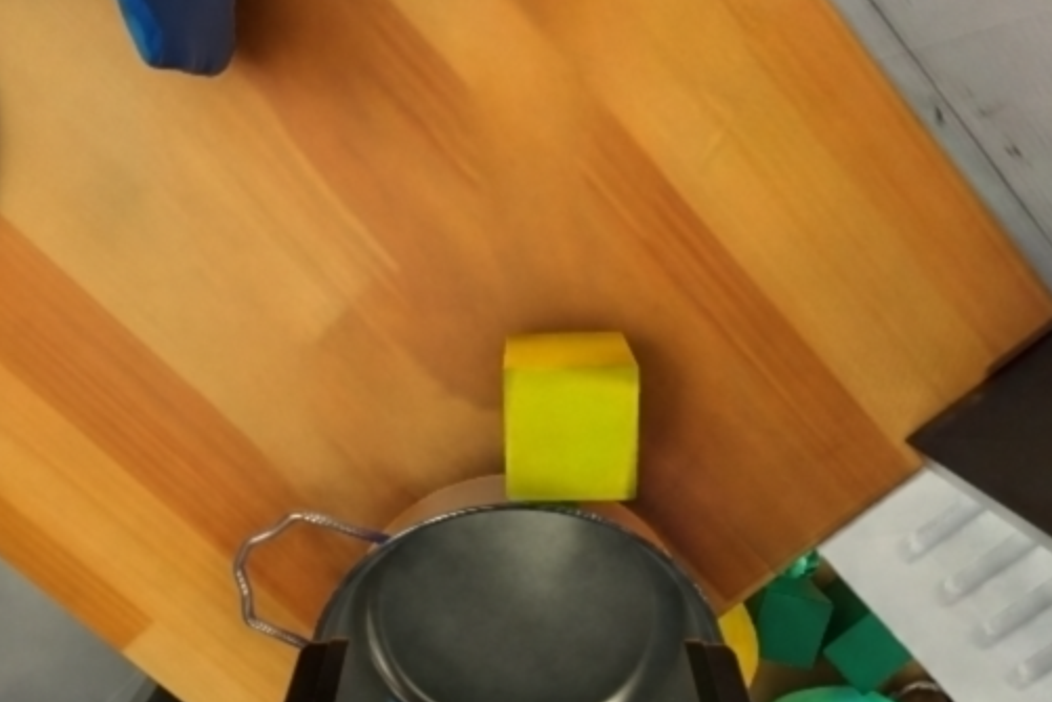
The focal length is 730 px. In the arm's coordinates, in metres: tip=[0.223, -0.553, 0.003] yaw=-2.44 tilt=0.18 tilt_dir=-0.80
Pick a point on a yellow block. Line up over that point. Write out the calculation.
Yellow block: at (555, 389)
Going straight down, the gripper lands at: (517, 476)
Gap right in the image ≈ 0.007 m
Gap up in the image ≈ 0.032 m
Image right, in the arm's axes = (cos(yaw), sin(yaw)) = (cos(-2.44), sin(-2.44)) = (-0.764, -0.645)
Image up, in the arm's axes = (-sin(yaw), cos(yaw)) = (0.645, -0.764)
Move = gap right × image right + gap up × image up = 0.007 × (-0.764, -0.645) + 0.032 × (0.645, -0.764) = (0.015, -0.029) m
New position = tip + move = (0.223, -0.553) + (0.015, -0.029) = (0.238, -0.582) m
Distance to move = √(0.015² + (-0.029)²) = 0.033 m
Lined up before the move (within 0.02 m)? 0.033 ≥ 0.02, so no
